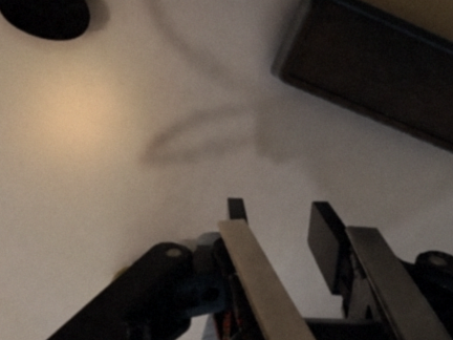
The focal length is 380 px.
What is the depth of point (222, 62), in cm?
22.7
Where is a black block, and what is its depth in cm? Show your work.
Location: (393, 72)
Edge pixels: (377, 122), (420, 27)
Size in pixels = √((420 − 377)² + (122 − 27)²) = 104 px
True size ≈ 5.2 cm
Distance from the camera = focal length × true size ÷ size in pixels = 380 × 5.2 ÷ 104 = 19.0 cm
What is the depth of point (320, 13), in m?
0.19
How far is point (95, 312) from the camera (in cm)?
9.1
